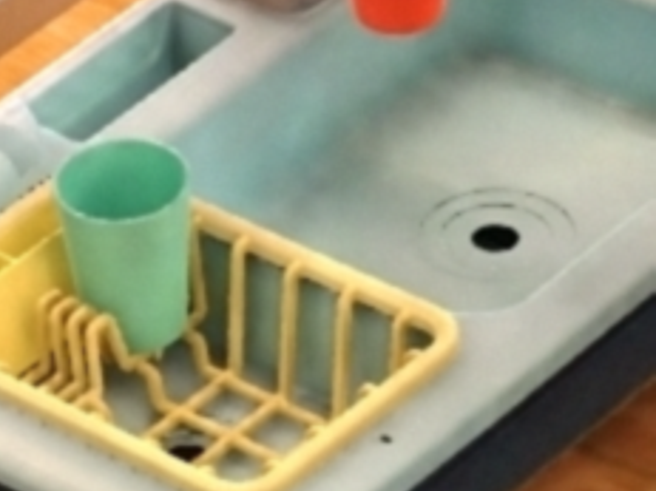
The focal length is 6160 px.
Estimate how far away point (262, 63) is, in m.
2.366
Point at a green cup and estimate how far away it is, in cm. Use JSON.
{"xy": [112, 211], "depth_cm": 228.2}
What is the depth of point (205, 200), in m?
2.355
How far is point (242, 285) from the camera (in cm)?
226.8
